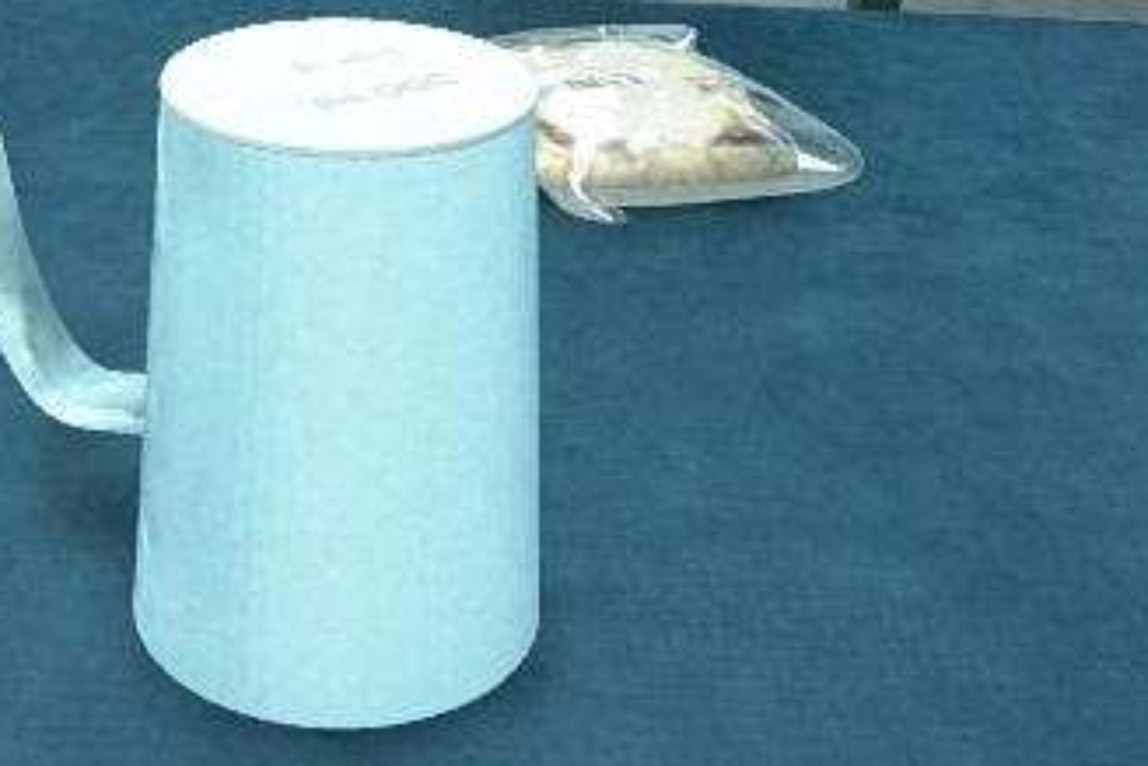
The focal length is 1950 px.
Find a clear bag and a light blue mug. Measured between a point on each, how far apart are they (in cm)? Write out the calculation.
Clear bag: at (649, 124), depth ~ 54.6 cm
Light blue mug: at (404, 187), depth ~ 30.1 cm
Difference in the image plane ~ 8.0 cm
Depth difference = 54.6 - 30.1 = 24.5 cm
Total distance = sqrt(difference in the image plane**2 + depth difference**2) = sqrt(8.0**2 + 24.5**2) = 25.8 cm
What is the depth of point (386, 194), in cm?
30.0
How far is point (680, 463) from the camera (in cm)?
41.9
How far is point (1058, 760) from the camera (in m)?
0.331
